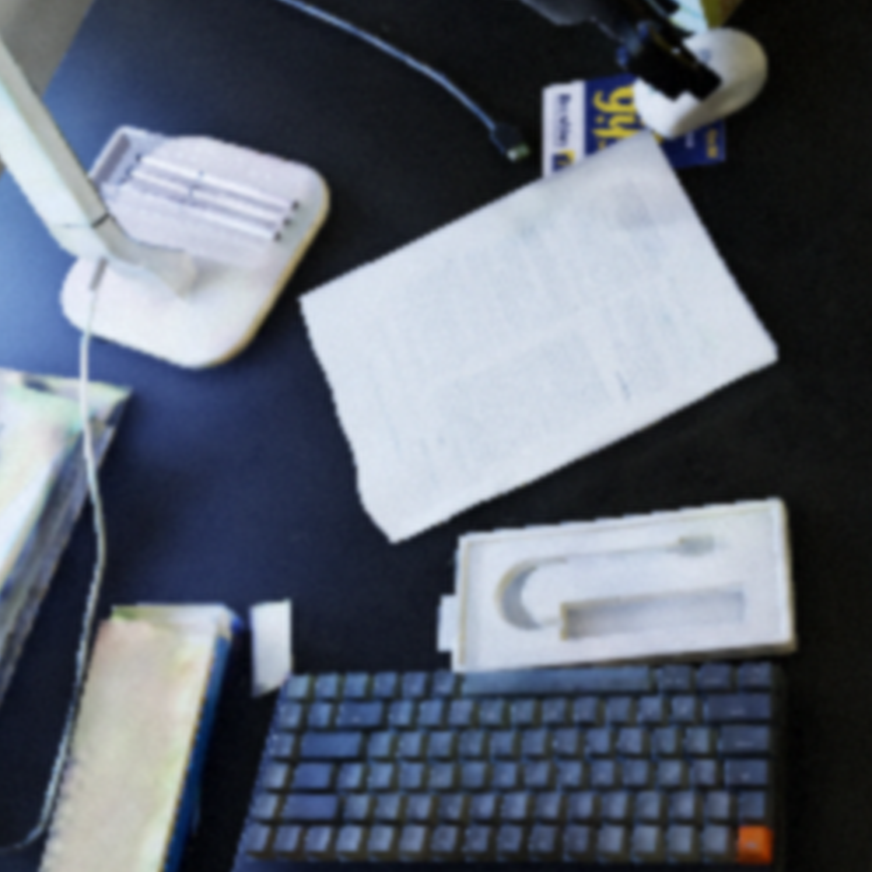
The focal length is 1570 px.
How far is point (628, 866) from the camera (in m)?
0.842
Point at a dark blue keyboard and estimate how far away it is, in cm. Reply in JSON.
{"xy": [667, 835], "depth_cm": 84.3}
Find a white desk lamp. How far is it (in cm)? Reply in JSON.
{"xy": [166, 320], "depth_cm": 114.5}
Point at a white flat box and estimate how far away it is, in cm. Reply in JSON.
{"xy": [586, 604], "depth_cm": 95.6}
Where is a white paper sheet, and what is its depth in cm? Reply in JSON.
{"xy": [534, 344], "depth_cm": 106.7}
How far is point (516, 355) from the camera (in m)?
1.066
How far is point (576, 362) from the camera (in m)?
1.052
